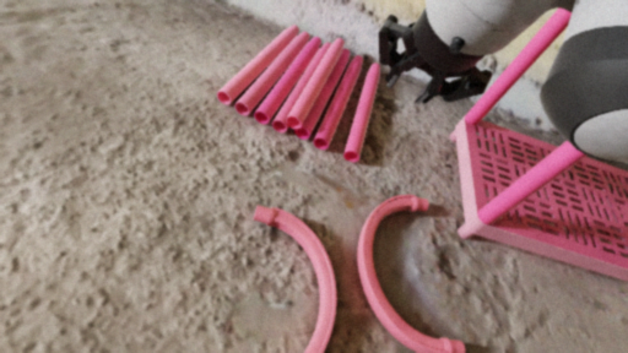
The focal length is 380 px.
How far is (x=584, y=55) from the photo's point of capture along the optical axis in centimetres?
21.7

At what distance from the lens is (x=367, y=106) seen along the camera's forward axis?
64.3cm

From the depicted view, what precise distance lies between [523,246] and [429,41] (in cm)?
36.1

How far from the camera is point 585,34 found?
22.5 centimetres

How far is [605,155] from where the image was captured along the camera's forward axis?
239 millimetres

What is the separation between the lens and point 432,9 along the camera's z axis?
328mm

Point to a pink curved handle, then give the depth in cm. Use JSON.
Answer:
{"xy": [372, 281], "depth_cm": 46.3}

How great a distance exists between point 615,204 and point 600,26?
1.832 feet

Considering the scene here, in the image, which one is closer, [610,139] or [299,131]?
[610,139]

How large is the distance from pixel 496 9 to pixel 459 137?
1.294ft

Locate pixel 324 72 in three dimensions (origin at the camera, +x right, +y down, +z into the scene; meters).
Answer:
(0.017, -0.172, 0.635)

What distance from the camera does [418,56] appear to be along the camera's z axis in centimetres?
40.9

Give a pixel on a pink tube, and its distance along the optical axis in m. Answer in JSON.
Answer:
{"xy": [359, 136], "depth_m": 0.596}

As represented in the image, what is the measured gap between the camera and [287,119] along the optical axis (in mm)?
570

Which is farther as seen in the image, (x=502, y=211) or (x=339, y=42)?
(x=339, y=42)

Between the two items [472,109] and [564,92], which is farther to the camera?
[472,109]

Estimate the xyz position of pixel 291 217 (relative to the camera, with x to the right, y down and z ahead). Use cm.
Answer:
(-2.8, 5.2, 47.9)

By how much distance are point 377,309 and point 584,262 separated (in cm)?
34.4

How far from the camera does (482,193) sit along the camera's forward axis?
0.563 m
